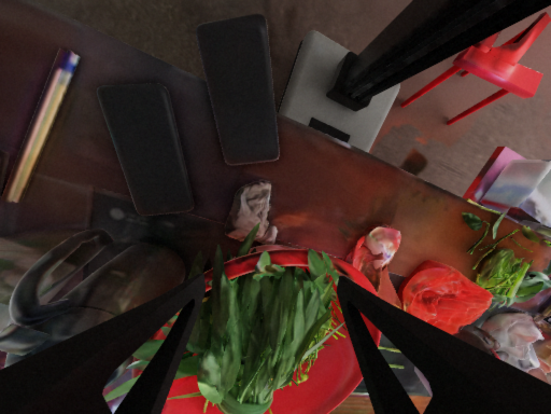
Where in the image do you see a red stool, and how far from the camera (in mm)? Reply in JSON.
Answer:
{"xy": [502, 65], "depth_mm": 534}

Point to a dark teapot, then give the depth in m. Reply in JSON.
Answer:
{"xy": [140, 286], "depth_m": 0.201}

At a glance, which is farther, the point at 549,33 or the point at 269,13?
the point at 549,33

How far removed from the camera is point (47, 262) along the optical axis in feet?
0.535

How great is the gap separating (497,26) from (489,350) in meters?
0.672

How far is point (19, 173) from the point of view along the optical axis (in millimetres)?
209

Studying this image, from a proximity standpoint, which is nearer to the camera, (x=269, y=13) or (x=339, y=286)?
(x=339, y=286)

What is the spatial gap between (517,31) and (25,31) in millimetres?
1869

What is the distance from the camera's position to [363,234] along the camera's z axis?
29.8 cm

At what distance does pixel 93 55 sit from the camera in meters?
0.189

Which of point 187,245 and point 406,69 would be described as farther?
point 406,69

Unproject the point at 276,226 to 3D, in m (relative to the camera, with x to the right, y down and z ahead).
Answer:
(0.001, 0.034, 0.274)

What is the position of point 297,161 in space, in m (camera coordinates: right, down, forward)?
(0.035, -0.072, 0.251)

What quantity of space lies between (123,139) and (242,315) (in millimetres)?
261

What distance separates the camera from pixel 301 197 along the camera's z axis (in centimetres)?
27.0

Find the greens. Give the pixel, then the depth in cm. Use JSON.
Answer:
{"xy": [312, 277], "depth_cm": 17.4}

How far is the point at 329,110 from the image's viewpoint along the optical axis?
690 mm

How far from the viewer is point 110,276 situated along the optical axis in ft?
0.638

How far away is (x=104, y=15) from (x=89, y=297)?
1.153 metres

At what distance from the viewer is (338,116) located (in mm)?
702

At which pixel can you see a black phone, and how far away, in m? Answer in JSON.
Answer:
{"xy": [250, 98], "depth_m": 0.210}
